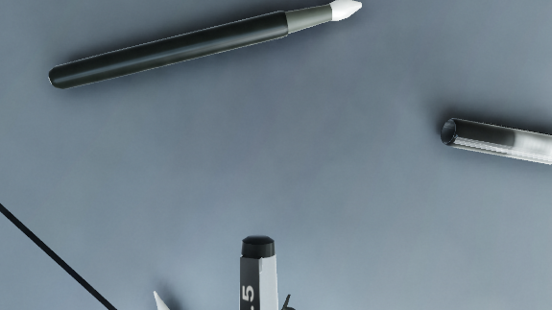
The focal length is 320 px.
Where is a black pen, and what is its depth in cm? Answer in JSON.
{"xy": [224, 42], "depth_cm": 13.2}
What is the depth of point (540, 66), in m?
0.135
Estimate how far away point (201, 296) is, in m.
0.138
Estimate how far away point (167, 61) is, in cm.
13.5
